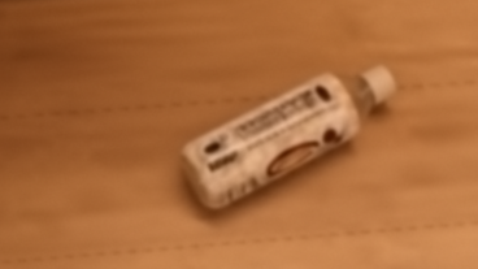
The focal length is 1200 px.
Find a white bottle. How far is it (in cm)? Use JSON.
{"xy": [309, 118], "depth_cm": 107.8}
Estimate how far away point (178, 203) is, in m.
1.099
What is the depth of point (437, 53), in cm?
119.3
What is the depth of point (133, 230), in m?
1.083
